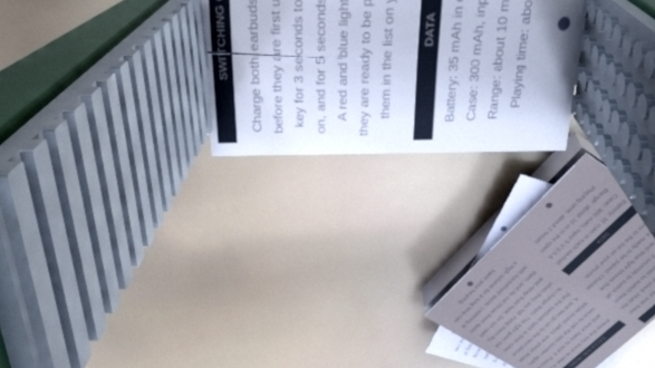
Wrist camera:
Question: What's the range from the camera to the spot at pixel (473, 359) in mm?
Answer: 267 millimeters

Question: The spot at pixel (175, 293) or the spot at pixel (267, 37): which one is farther away from the camera?
Answer: the spot at pixel (175, 293)

Question: Between the spot at pixel (594, 70) and the spot at pixel (106, 206), what's closest to the camera?
Answer: the spot at pixel (106, 206)

Question: From the camera, how far is the spot at pixel (312, 32) in mm?
Answer: 111 millimeters

Question: What depth does the camera see the spot at pixel (331, 241) at in mm?
Answer: 260 millimeters

Question: how far between the spot at pixel (267, 37) and the spot at pixel (473, 359)
(in mm)
Answer: 188 millimeters

